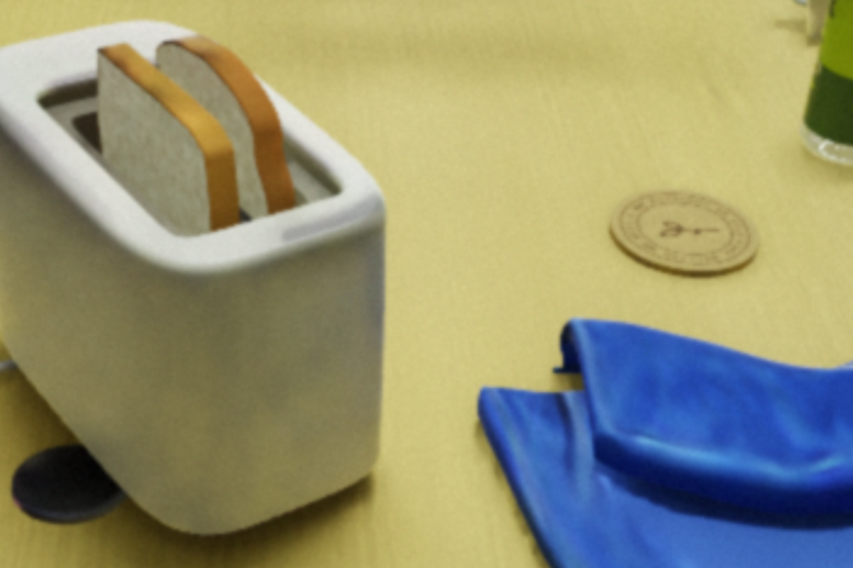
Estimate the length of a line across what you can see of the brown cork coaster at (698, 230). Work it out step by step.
Actual size ≈ 9.8 cm
Edges: (609, 224), (759, 242)
Size in pixels = √((759 − 609)² + (242 − 224)²) = 151 px
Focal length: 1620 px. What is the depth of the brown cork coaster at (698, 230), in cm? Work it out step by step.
Distance from the camera = focal length × actual size ÷ size in pixels = 1620 × 9.8 ÷ 151 = 105.1 cm
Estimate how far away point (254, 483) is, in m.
0.772
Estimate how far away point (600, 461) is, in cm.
84.4
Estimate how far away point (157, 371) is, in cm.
72.2
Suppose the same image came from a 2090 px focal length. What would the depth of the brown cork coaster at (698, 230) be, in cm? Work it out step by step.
Distance from the camera = focal length × actual size ÷ size in pixels = 2090 × 9.8 ÷ 151 = 135.6 cm
